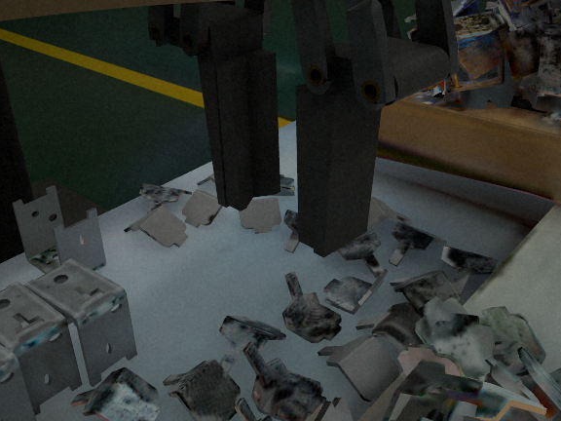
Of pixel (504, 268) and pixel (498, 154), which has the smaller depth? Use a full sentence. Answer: Of the two, pixel (504, 268) and pixel (498, 154), the one nearest the camera is pixel (504, 268).
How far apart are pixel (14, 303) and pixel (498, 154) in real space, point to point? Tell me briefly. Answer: Pixel (14, 303) and pixel (498, 154) sit about 21.9cm from each other.
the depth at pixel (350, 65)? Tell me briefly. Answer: The image puts pixel (350, 65) at a depth of 18.2cm.
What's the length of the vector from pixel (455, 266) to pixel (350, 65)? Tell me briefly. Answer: Pixel (455, 266) and pixel (350, 65) are 13.3cm apart.
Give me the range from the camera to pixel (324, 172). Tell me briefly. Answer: Pixel (324, 172) sits 20.6cm from the camera.
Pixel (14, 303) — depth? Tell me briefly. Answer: From the lens, pixel (14, 303) is about 23.1cm away.
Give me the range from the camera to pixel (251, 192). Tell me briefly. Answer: Along the camera's viewing axis, pixel (251, 192) is 25.6cm out.
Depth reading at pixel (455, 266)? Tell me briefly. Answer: Pixel (455, 266) appears at a camera distance of 28.6cm.
